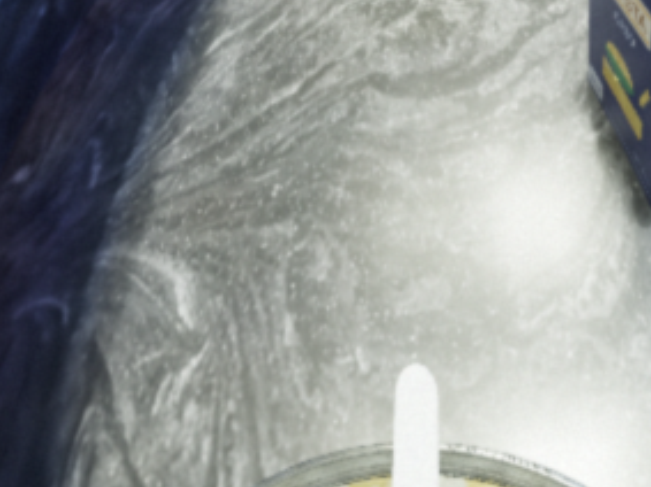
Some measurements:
(1) For this photo, is the spot at [65, 352] or the spot at [281, 345] closer to the camera? Reply in plain English.
Solution: Of the spot at [65, 352] and the spot at [281, 345], the lower depth value goes to the spot at [281, 345].
(2) For this photo, is the spot at [134, 400] or the spot at [83, 65] closer to the camera? Reply in plain English.
Solution: Of the spot at [134, 400] and the spot at [83, 65], the lower depth value goes to the spot at [134, 400].
(3) For this photo, is the spot at [233, 19] or the spot at [67, 228] closer to the camera? Reply in plain English.
Solution: Of the spot at [233, 19] and the spot at [67, 228], the lower depth value goes to the spot at [67, 228].
(4) the spot at [638, 214] further than 60 cm from cam
Answer yes or no.
Solution: No
(5) What's the distance between the spot at [134, 400] and the spot at [233, 19]? Reply in plain English.
Solution: The vector from the spot at [134, 400] to the spot at [233, 19] has a length of 34.7 cm.
